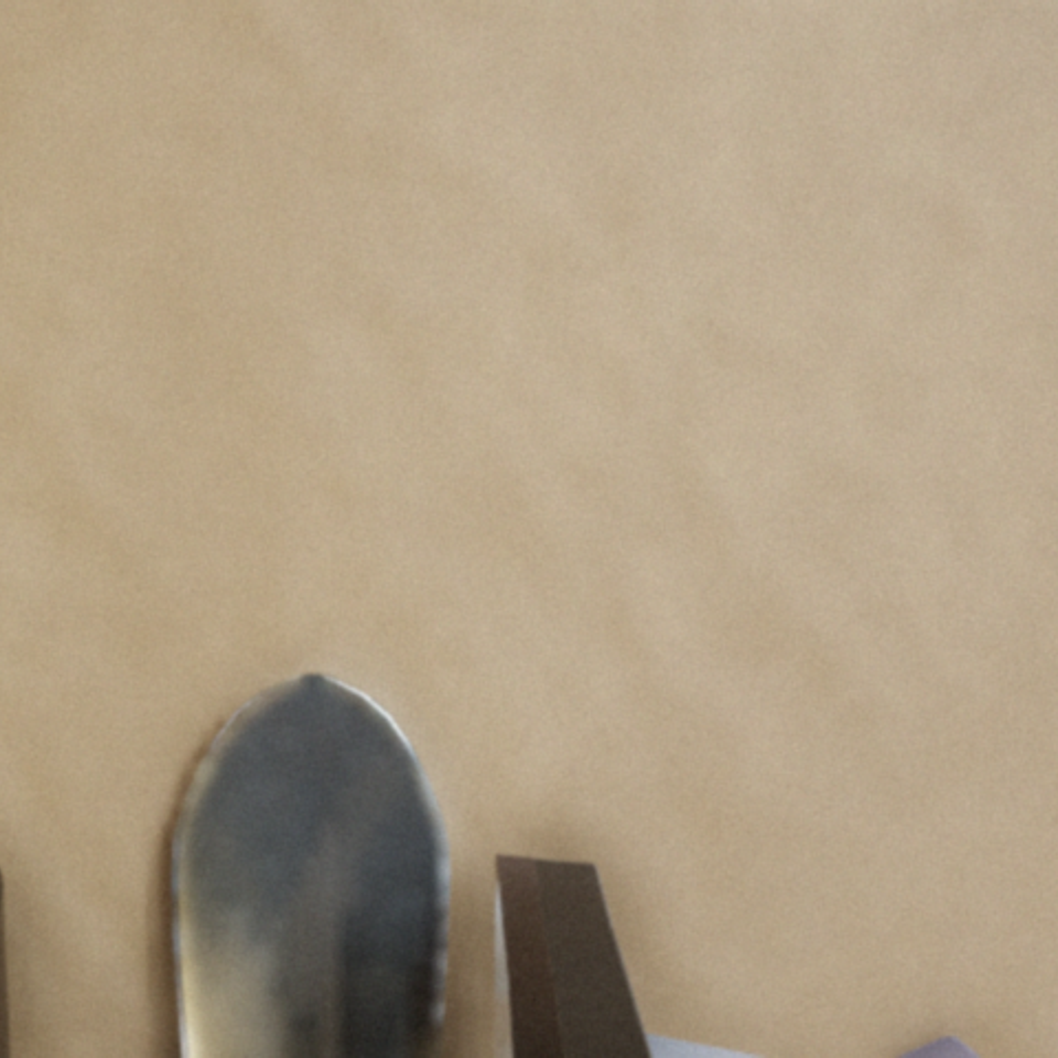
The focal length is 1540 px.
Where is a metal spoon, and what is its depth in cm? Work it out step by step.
Position in the image: (353, 873)
Edge pixels: (172, 865), (449, 865)
Apparent size = 449 − 172 = 277 px
Physical size ≈ 2.0 cm
Distance from the camera = focal length × physical size / apparent size = 1540 × 2.0 / 277 = 11.1 cm
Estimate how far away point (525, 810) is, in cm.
11.4
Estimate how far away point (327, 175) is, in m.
0.11
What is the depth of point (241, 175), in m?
0.11
